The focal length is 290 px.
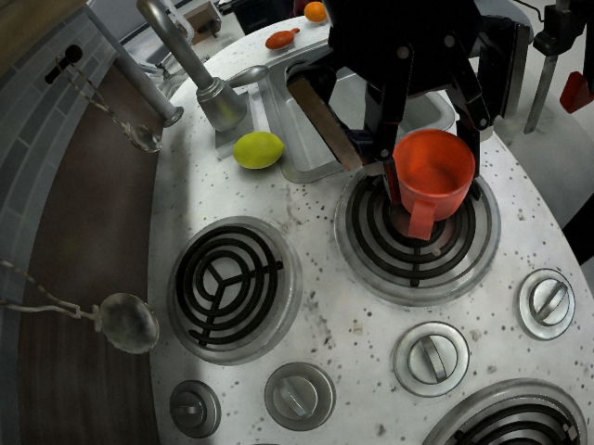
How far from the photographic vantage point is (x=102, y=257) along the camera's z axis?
0.752 ft

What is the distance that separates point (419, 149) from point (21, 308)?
265 millimetres

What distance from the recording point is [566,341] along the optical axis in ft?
0.423

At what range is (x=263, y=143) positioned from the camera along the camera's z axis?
263mm

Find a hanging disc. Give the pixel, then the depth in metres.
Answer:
[128, 324], 0.171 metres

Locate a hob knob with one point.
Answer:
(191, 417)

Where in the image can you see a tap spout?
[156,12]

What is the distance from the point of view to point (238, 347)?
8.14 inches

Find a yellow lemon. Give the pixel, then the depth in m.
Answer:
(270,150), 0.265 m

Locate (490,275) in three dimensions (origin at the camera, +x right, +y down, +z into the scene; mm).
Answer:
(139, 38, 174)

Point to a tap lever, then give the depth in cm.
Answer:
(251, 73), 32.0 cm

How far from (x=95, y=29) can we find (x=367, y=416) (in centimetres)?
48.7

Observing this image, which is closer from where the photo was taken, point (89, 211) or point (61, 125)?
point (61, 125)

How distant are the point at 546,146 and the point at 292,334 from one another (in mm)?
1079

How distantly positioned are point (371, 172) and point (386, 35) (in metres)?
0.081

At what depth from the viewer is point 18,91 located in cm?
13.7

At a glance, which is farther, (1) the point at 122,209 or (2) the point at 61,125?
(1) the point at 122,209

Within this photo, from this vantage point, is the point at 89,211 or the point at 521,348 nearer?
the point at 521,348

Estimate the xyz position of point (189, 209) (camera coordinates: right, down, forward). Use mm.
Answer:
(-118, -14, 304)

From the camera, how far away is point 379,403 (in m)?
0.163

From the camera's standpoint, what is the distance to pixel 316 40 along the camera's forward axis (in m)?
0.387

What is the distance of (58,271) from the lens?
17.6 cm

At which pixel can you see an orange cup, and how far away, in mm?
(432, 192), 196 mm
